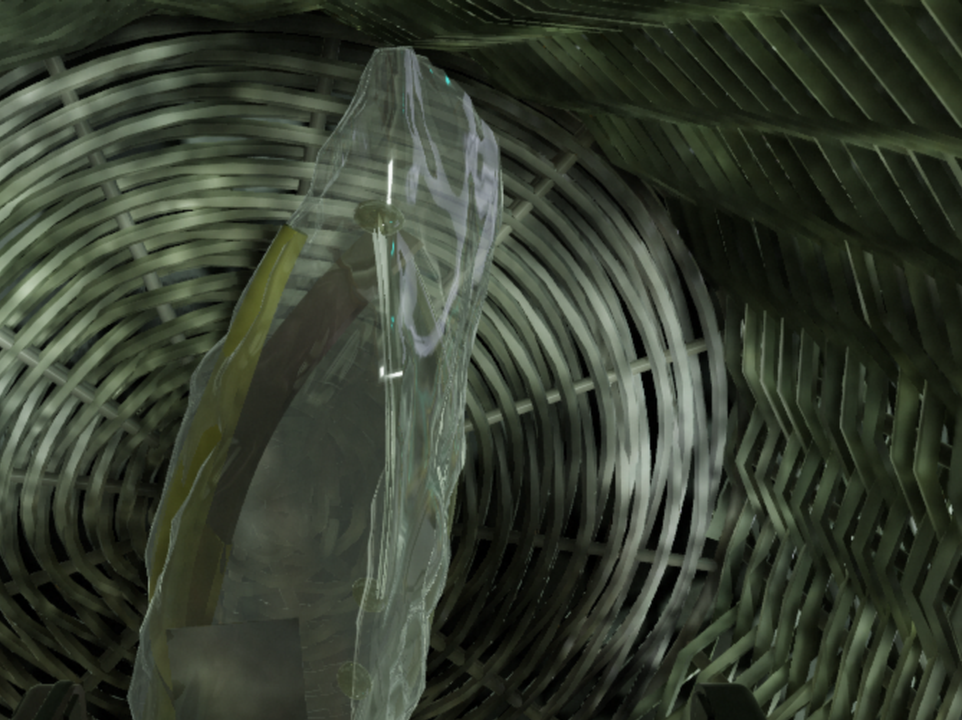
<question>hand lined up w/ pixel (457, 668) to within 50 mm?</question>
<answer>yes</answer>
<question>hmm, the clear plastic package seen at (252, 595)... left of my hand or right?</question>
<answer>left</answer>
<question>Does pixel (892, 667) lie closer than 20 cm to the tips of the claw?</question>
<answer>yes</answer>
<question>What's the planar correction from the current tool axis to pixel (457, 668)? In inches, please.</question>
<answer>right 0.5, down 1.3</answer>
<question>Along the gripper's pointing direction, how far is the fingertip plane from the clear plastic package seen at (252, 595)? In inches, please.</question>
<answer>1.0</answer>
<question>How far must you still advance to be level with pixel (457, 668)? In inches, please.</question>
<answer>2.6</answer>
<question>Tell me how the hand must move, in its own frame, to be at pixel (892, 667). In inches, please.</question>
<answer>right 3.3, down 0.5, forward 1.3</answer>
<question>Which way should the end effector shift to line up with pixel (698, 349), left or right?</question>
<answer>right</answer>
